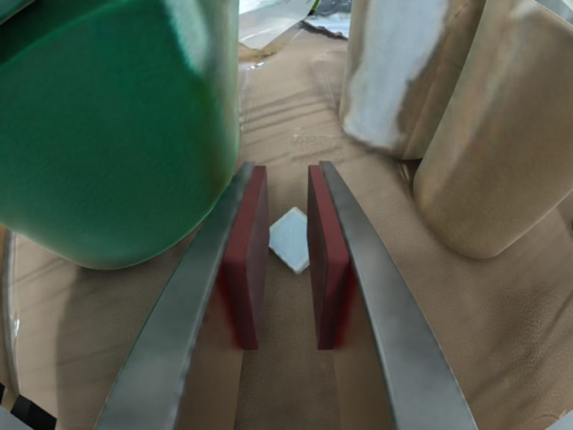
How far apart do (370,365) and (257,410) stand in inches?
2.87

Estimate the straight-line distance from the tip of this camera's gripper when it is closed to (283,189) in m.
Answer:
0.04

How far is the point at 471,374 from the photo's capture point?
0.241 feet

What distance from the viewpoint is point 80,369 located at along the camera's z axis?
76mm

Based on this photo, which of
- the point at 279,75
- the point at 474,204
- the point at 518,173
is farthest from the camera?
the point at 279,75

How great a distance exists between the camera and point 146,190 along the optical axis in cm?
7.2

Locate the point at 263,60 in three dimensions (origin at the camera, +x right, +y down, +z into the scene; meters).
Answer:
(-0.018, -0.121, 0.187)

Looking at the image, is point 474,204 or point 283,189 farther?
point 283,189

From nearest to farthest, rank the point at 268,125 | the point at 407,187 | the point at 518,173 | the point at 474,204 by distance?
the point at 518,173 < the point at 474,204 < the point at 407,187 < the point at 268,125

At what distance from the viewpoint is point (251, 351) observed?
8.5 centimetres

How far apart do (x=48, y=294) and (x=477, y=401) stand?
0.640 ft

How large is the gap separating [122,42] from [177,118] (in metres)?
0.03

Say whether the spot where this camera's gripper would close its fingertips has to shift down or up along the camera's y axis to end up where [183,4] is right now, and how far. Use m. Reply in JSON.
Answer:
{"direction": "up", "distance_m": 0.043}

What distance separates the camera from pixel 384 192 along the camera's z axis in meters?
0.12

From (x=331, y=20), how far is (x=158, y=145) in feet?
0.80

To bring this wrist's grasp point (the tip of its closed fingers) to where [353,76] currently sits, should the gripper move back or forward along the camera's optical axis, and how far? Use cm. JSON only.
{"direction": "forward", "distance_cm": 3.2}

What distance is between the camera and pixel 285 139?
13.7 cm

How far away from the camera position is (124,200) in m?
0.07

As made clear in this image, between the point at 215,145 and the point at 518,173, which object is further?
the point at 215,145

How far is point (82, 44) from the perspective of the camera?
3.1cm

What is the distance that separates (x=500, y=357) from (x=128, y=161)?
0.15 metres

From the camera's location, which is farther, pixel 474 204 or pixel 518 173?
pixel 474 204

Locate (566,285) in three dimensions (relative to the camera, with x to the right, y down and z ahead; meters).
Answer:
(0.151, 0.038, 0.085)

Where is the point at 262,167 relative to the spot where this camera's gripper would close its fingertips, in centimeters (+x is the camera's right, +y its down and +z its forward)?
(-0.7, -0.9, -0.8)

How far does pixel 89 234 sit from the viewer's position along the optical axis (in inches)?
2.74

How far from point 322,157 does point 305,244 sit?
0.161 ft

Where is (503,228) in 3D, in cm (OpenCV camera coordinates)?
(8.0, 0.5, 7.6)
